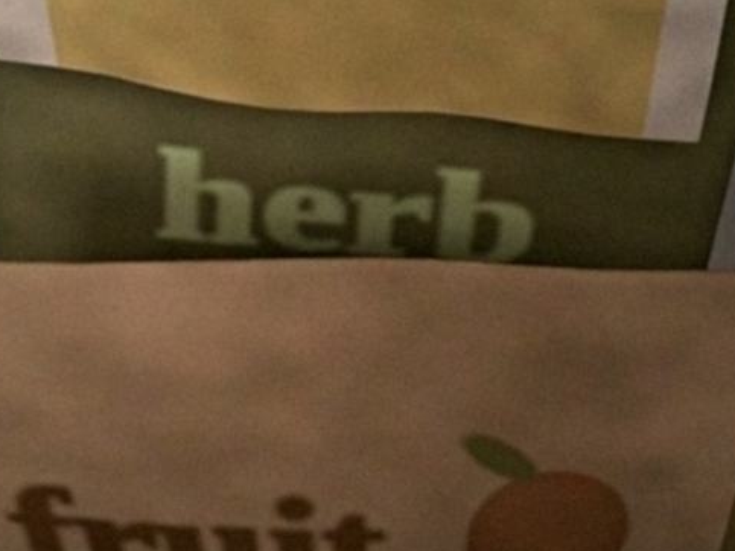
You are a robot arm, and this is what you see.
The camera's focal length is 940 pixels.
Query: distance camera the point at (416, 186)
I need it in inches. Reply in plain English.
Result: Roughly 3.5 inches from the viewpoint.
Query: what depth is the point at (207, 187) at
I need it in inches. Reply in plain English.
Result: Around 3.5 inches.
Query: Between the point at (116, 358) and the point at (533, 264), what's the distance? I need it in inches. Reply in plain English.
Result: It's about 1.6 inches.
Query: Could you estimate how far the point at (116, 358) is from the camera? I need it in inches. Reply in plain English.
Result: It's about 2.7 inches away.
Query: the depth at the point at (75, 311)? I need it in inches. Reply in plain English.
Result: Its depth is about 2.6 inches.
Query: Estimate the distance between the camera and the point at (533, 264). I need it in inches. Reply in plain English.
Result: The depth is 3.6 inches.
Query: Does the point at (688, 142) lie beyond 2 inches of the camera? True or false?
Result: True
